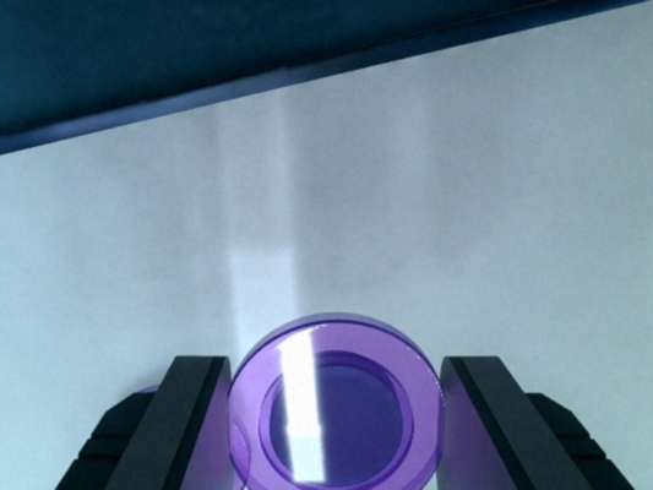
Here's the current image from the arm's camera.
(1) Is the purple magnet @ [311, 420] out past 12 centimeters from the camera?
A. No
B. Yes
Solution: A. No
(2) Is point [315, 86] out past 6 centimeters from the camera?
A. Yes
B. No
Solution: A. Yes
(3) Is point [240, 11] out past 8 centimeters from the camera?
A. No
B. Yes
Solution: B. Yes
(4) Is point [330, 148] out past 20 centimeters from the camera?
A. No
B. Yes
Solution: A. No
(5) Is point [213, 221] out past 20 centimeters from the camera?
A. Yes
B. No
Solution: B. No
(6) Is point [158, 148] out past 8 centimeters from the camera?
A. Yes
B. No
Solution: A. Yes
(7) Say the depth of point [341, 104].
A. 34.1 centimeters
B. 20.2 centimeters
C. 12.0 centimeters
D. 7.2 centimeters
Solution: C. 12.0 centimeters
